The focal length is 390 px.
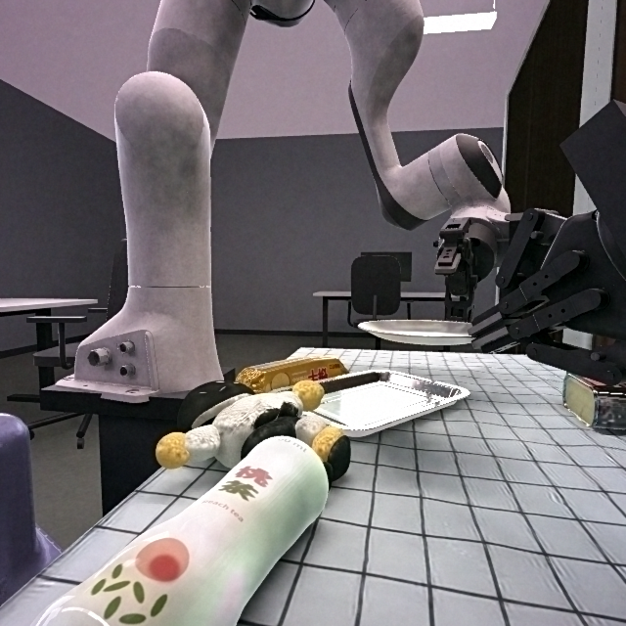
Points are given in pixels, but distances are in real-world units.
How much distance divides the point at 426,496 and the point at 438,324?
0.188m

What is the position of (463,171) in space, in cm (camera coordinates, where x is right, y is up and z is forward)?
(21.5, 20.2, 56.0)

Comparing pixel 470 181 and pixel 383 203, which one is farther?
pixel 383 203

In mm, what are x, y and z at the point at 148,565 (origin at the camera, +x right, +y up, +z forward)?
(-65, -100, 155)

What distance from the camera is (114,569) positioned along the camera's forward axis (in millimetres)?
154

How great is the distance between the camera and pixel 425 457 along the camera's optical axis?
1.248 ft

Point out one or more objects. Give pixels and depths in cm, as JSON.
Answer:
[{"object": "bottle", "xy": [195, 551], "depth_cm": 16.6}, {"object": "round plate", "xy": [416, 328], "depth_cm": 43.2}]

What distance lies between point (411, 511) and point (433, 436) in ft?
0.495

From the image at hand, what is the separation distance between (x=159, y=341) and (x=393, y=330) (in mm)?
291

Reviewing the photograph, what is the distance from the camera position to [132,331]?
501mm

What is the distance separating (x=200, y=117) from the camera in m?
0.445

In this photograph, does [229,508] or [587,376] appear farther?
[587,376]

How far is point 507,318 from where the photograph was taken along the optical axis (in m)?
0.293

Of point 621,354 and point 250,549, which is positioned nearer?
point 250,549

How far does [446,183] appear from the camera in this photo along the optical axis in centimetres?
57.8

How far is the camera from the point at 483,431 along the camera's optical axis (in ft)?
1.451

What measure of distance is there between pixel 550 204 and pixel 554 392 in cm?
72.0

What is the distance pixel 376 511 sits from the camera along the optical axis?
0.951ft
